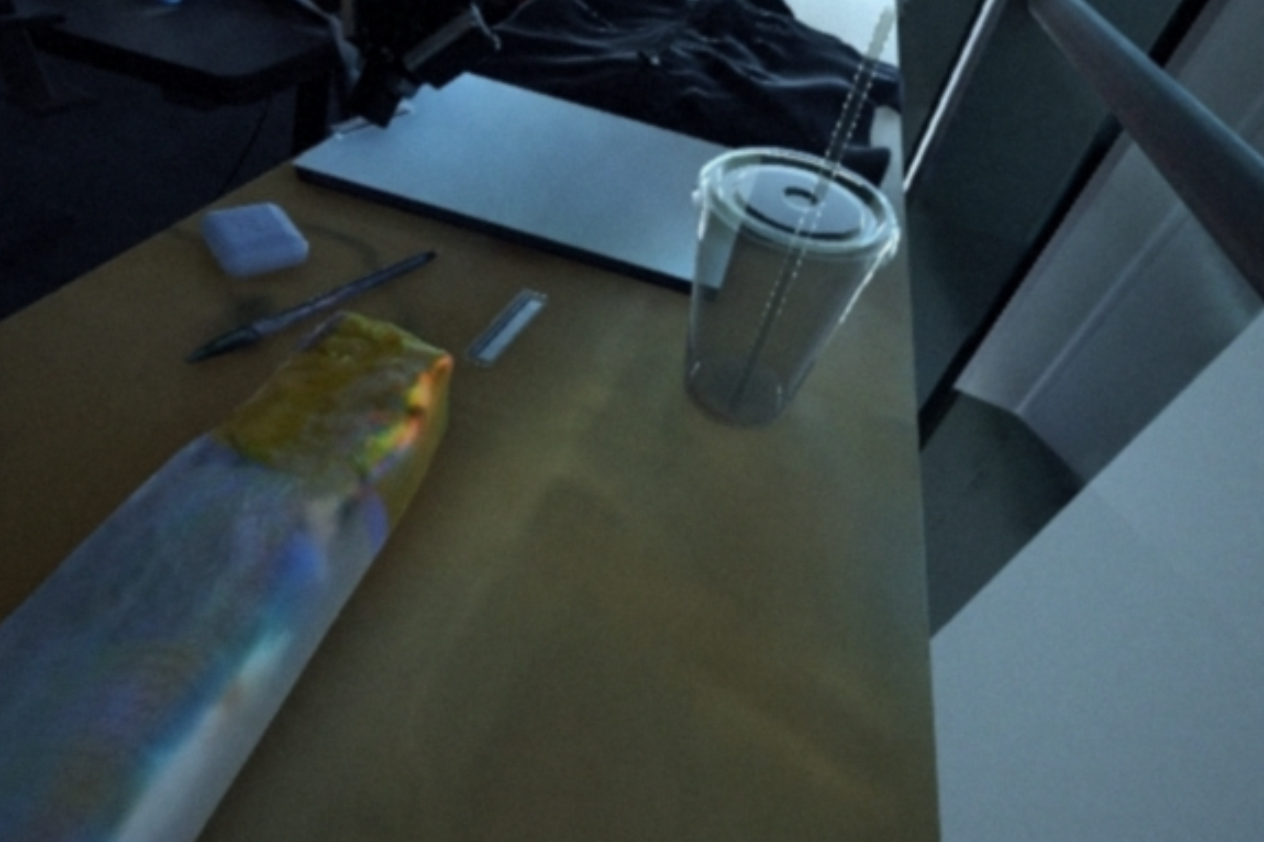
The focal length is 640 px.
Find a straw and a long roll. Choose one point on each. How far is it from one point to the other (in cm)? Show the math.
Straw: pixel (856, 97), depth ~ 27.5 cm
Long roll: pixel (163, 614), depth ~ 17.4 cm
Offset across the image ~ 28.1 cm
Depth offset = 27.5 - 17.4 = 10.1 cm
Distance = sqrt(offset across the image**2 + depth offset**2) = sqrt(28.1**2 + 10.1**2) = 29.9 cm
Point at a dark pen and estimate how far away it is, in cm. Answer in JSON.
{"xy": [300, 311], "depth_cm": 33.7}
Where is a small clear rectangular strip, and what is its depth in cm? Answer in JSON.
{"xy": [524, 306], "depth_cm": 37.9}
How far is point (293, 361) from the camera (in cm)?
25.0
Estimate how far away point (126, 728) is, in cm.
15.5
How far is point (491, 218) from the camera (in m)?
0.42
